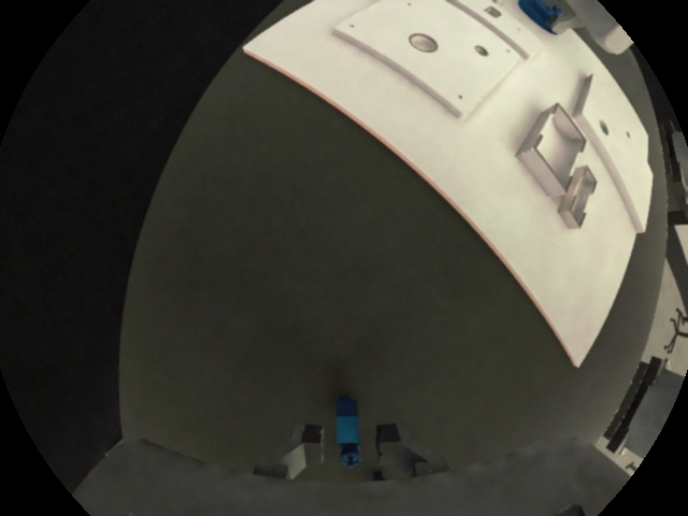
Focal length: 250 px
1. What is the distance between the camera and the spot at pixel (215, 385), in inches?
5.5 in
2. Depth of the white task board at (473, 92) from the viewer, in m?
0.121 m
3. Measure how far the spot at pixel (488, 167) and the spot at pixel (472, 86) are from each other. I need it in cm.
5.7 cm
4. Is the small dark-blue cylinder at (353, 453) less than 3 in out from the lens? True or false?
False
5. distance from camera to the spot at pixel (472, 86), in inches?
4.8 in
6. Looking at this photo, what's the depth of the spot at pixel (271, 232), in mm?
138 mm
